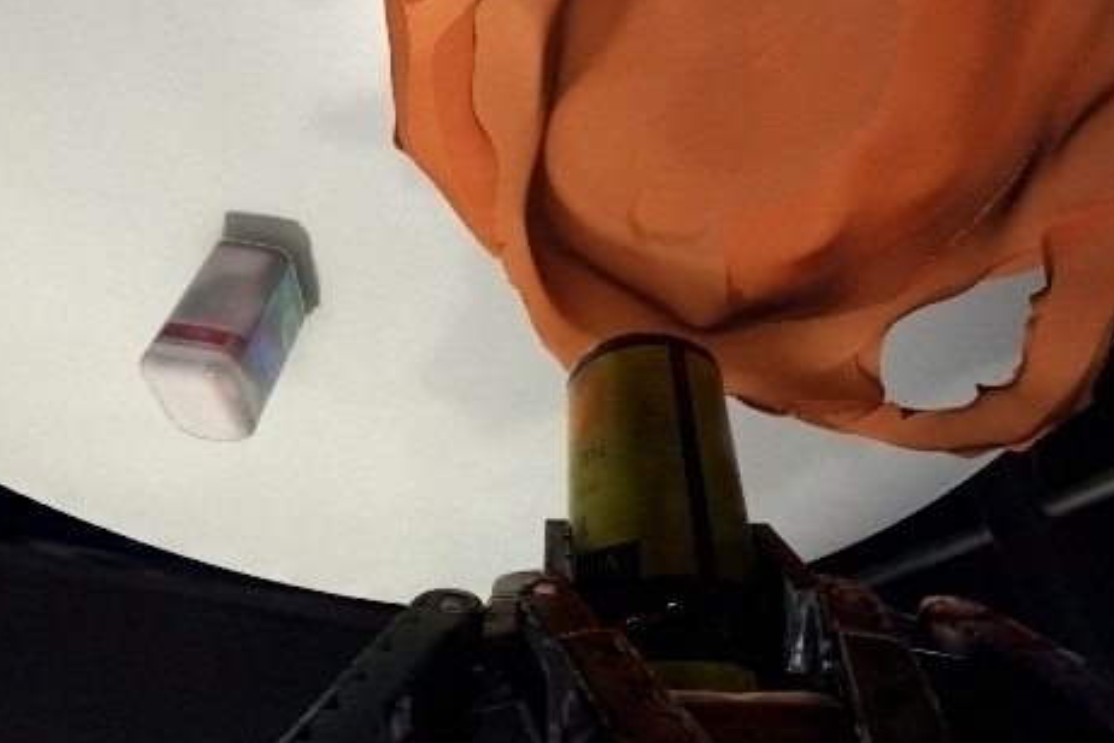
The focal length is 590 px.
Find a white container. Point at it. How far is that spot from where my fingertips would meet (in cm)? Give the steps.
Where the fingertips would meet: at (654, 553), depth ≈ 16.8 cm
White container: at (218, 324), depth ≈ 27.7 cm
Forward = object depth - fingertip depth = 27.7 - 16.8 = 10.9 cm
Right of the fingertips ≈ -18.6 cm
Down from the fingertips ≈ -8.3 cm
Total distance = √(forward² + right² + down²) = √(10.9² + (-18.6)² + (-8.3)²) = 23.1 cm
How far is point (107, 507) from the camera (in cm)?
60.0
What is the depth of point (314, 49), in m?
0.238
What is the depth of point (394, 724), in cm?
8.2
